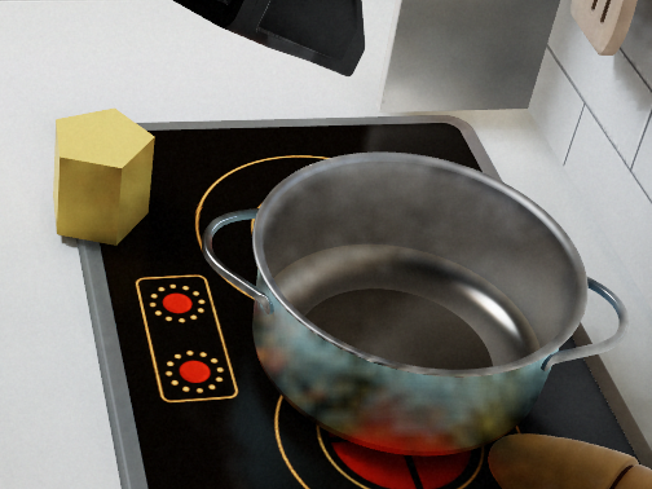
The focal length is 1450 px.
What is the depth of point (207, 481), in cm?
49.3
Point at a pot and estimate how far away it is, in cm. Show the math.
Position in the image: (357, 300)
Edge pixels: (306, 166), (514, 427)
Span in the image = √((514 - 306)² + (427 - 166)²) = 334 px
Real span ≈ 12.5 cm
Depth = focal length × real span / span in the image = 1450 × 12.5 / 334 = 54.3 cm
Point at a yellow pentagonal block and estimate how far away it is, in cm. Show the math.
Position in the image: (93, 210)
Edge pixels: (99, 241), (106, 110)
Span in the image = √((106 - 99)² + (241 - 110)²) = 131 px
Real span ≈ 5.3 cm
Depth = focal length × real span / span in the image = 1450 × 5.3 / 131 = 58.7 cm
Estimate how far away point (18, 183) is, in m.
0.616
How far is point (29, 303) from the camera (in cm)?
55.8
